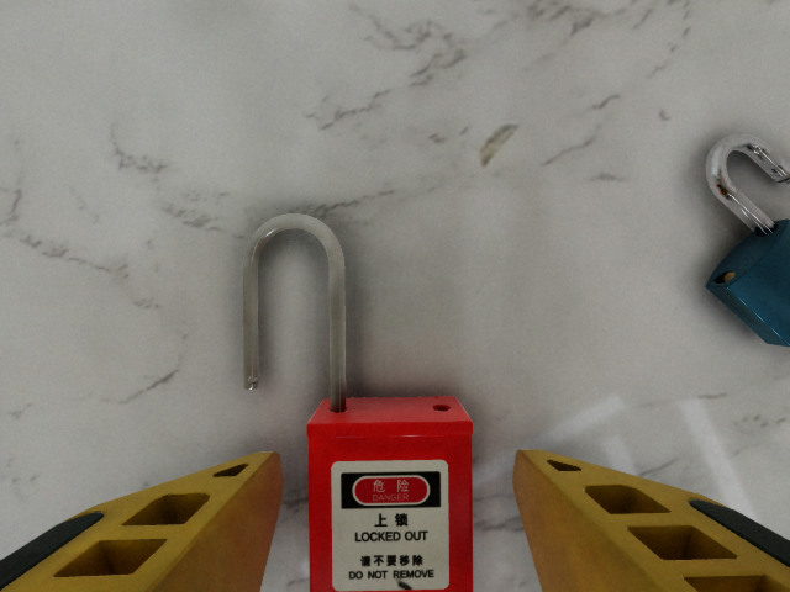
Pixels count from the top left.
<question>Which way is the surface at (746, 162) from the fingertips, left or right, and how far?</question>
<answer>Maybe 101 millimeters to the right.</answer>
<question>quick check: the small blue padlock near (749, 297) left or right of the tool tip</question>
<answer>My answer: right.</answer>
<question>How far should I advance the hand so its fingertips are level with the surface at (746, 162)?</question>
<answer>About 32 millimeters, forward only.</answer>
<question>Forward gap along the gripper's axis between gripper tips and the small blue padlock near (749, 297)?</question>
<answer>Approx. 10 millimeters.</answer>
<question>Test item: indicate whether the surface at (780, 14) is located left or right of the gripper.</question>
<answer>Right, I think.</answer>
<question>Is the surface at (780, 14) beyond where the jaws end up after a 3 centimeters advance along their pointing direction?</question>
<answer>Yes.</answer>
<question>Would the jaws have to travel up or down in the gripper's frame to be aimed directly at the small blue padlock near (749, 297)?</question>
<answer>It's up in the gripper's frame.</answer>
